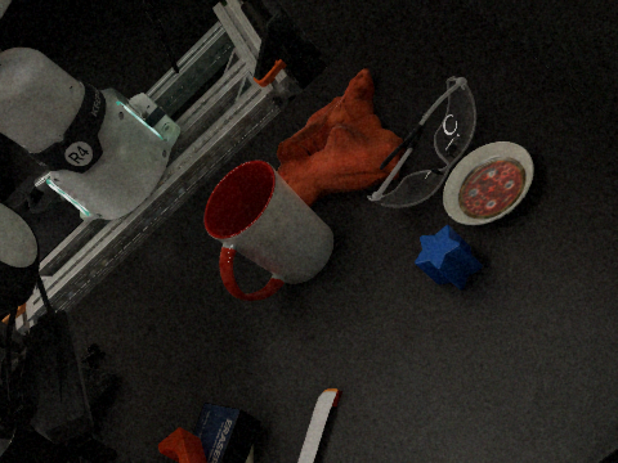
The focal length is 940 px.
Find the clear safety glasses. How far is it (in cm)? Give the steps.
Location: (420, 183)
Opposite edges: (385, 206), (472, 96)
Size in pixels = √((472 - 385)² + (206 - 96)²) = 140 px
Actual size ≈ 13.3 cm
Distance from the camera = focal length · actual size / size in pixels = 940 · 13.3 / 140 = 89.3 cm
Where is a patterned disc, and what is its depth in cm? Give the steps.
Location: (504, 178)
Opposite edges: (453, 219), (523, 149)
Size in pixels = √((523 - 453)² + (219 - 149)²) = 99 px
Actual size ≈ 8.7 cm
Distance from the camera = focal length · actual size / size in pixels = 940 · 8.7 / 99 = 82.6 cm
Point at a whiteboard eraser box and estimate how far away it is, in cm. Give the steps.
Location: (219, 427)
Opposite edges: (195, 425), (251, 446)
Size in pixels = √((251 - 195)² + (446 - 425)²) = 60 px
Actual size ≈ 5.8 cm
Distance from the camera = focal length · actual size / size in pixels = 940 · 5.8 / 60 = 90.9 cm
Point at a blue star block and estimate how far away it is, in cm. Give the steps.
Location: (444, 250)
Opposite edges: (423, 235), (467, 279)
Size in pixels = √((467 - 423)² + (279 - 235)²) = 62 px
Actual size ≈ 5.3 cm
Distance from the camera = focal length · actual size / size in pixels = 940 · 5.3 / 62 = 80.4 cm
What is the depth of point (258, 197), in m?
0.96
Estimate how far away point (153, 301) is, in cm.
111.0
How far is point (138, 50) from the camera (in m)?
1.57
